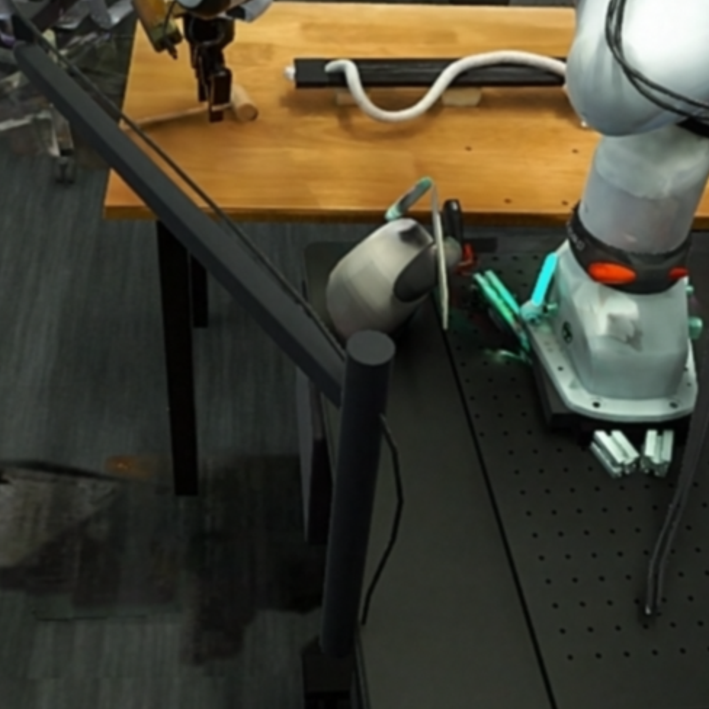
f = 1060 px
Operator: Camera distance of the rounded grey shell @ (387, 305)? No need to be exact.
Robot: about 1.1m
Operator: Depth of the white rope @ (454, 69) from the viewer? No need to be exact.
Robot: about 1.6m
Operator: What's the camera depth reading for the spot at pixel (637, 403)? No need to be exact.
Robot: about 1.1m
Operator: i need the depth for the spot at pixel (64, 138)
No need to be exact.
Robot: about 2.6m
Operator: Is the spot at pixel (323, 211) less than 1m away from where the picture was taken?
Robot: no
Operator: Find the depth of the spot at pixel (484, 204). No need to be exact.
Robot: about 1.5m
